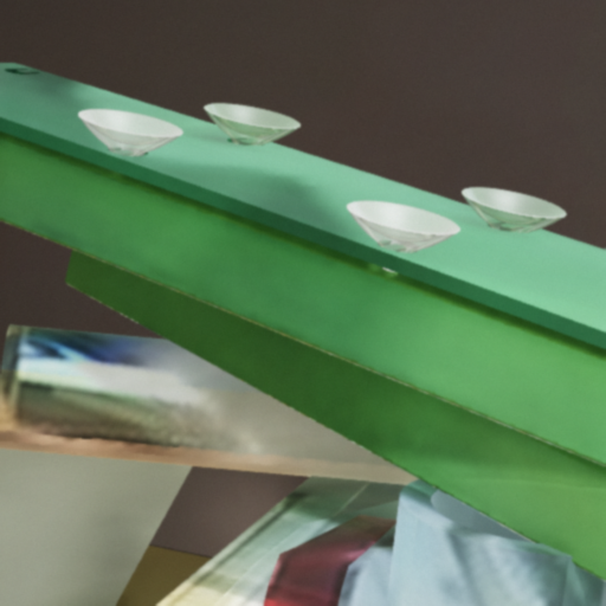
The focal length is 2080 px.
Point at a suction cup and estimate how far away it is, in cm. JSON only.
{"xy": [488, 204], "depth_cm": 85.0}
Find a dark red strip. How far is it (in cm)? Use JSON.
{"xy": [304, 573], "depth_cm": 80.1}
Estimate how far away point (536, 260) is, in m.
0.793
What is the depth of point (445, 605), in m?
0.753
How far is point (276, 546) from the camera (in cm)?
83.8
